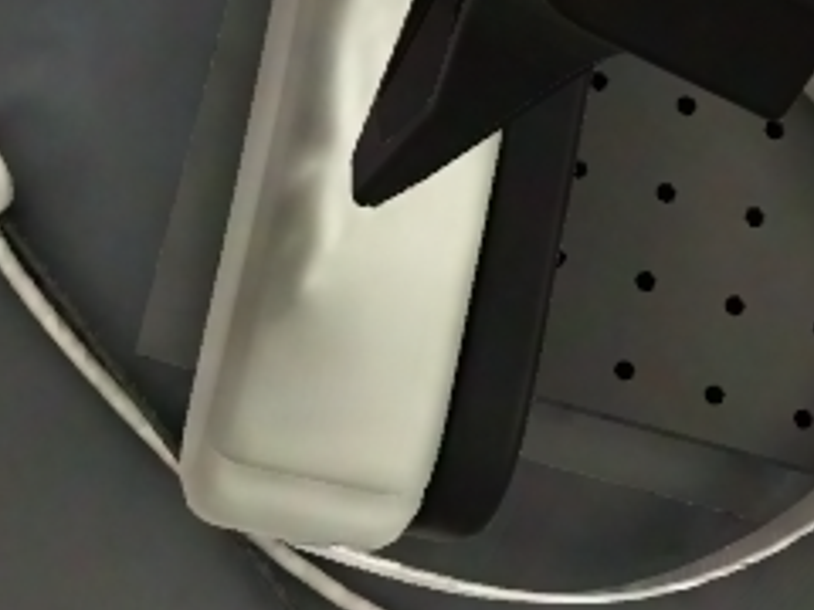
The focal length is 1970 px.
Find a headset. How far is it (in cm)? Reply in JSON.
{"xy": [388, 337], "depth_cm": 45.0}
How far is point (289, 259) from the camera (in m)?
0.452
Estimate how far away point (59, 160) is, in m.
0.544
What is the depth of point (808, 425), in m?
0.537
